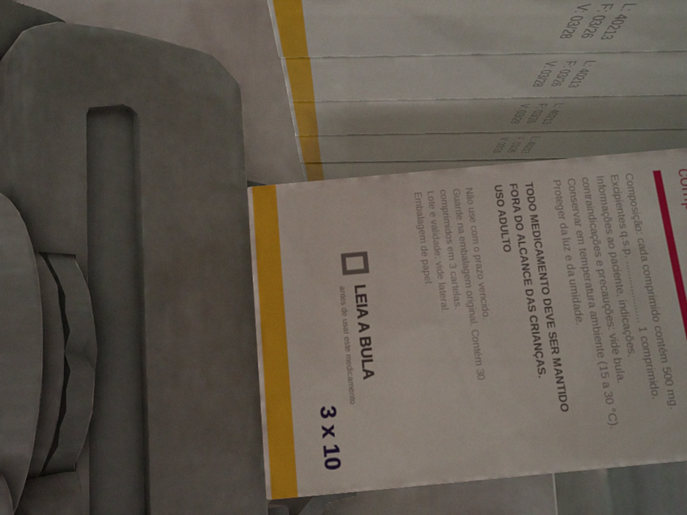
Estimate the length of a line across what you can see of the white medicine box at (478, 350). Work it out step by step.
True size ≈ 6.9 cm
Endpoints: (462, 167), (490, 478)
Size in the image = √((490 − 462)² + (478 − 167)²) = 312 px
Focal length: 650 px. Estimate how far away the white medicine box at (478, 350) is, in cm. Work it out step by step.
Depth = focal length × true size / size in the image = 650 × 6.9 / 312 = 14.4 cm
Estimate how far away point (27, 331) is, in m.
0.128
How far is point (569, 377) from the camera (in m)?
0.141
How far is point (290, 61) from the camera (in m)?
0.146
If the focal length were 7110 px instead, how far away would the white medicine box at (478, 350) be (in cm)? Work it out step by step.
Depth = focal length × true size / size in the image = 7110 × 6.9 / 312 = 157.2 cm
